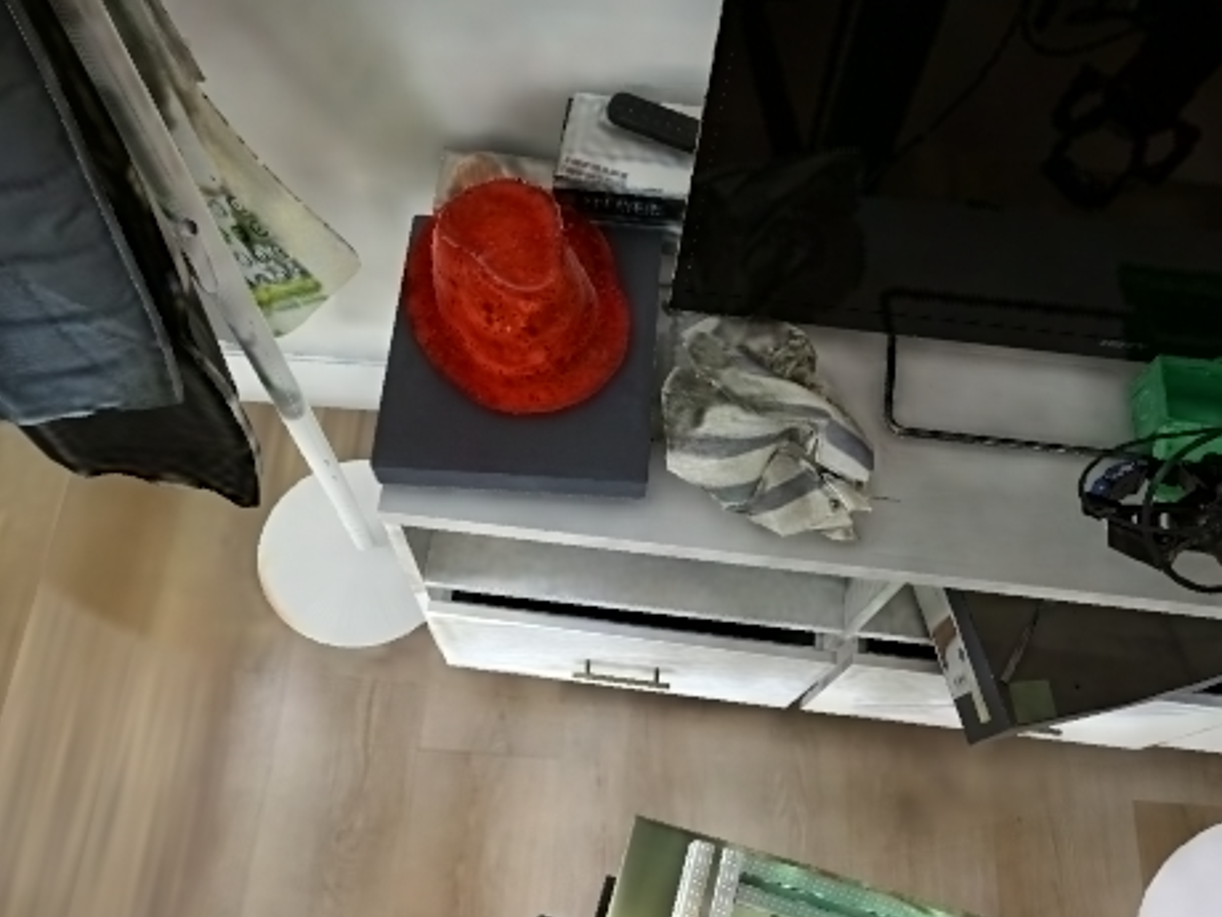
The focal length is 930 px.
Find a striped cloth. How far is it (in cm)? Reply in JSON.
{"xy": [774, 415], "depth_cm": 85.6}
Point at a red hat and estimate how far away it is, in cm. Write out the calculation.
Pixel: (561, 312)
Endpoints: (478, 185), (549, 411)
Size in the image = sqrt((549 - 478)^2 + (411 - 185)^2) = 237 px
Actual size ≈ 23.3 cm
Distance = focal length * actual size / size in the image = 930 * 23.3 / 237 = 91.4 cm
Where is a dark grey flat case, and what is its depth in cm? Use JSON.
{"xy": [421, 429], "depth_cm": 92.1}
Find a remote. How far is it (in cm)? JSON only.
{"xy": [676, 136], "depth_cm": 97.0}
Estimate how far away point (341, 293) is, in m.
1.372
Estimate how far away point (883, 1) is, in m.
0.658
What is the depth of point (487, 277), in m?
0.847
